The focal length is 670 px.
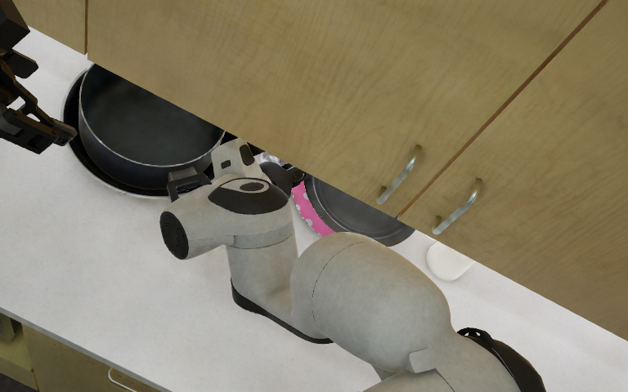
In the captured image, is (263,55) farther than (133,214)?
No

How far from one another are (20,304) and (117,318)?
14.4 centimetres

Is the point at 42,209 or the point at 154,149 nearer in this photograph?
the point at 42,209

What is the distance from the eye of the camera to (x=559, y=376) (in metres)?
1.23

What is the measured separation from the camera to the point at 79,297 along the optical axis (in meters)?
1.04

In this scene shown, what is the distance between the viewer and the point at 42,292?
1.02 metres

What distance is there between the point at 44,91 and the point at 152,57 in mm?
471

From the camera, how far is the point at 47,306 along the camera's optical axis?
40.07 inches

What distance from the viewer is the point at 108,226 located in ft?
3.62

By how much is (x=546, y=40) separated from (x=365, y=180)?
1.032 feet

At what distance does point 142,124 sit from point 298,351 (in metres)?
0.48

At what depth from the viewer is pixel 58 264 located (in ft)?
3.45

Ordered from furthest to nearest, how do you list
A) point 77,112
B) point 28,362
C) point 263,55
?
1. point 28,362
2. point 77,112
3. point 263,55

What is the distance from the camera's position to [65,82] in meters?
1.20

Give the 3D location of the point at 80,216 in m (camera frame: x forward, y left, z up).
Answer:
(1.098, 0.383, -0.033)

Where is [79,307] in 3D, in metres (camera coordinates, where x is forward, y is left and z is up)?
(1.031, 0.361, -0.172)

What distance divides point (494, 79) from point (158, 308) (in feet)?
2.19

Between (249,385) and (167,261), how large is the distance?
0.24m

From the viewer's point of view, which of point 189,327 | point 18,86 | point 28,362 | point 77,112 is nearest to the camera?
point 18,86

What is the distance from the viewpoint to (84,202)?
1.11m

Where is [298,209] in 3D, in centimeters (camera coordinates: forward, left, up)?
(121.0, 2.7, -2.4)

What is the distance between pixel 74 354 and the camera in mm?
1179

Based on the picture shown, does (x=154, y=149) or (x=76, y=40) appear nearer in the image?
(x=76, y=40)
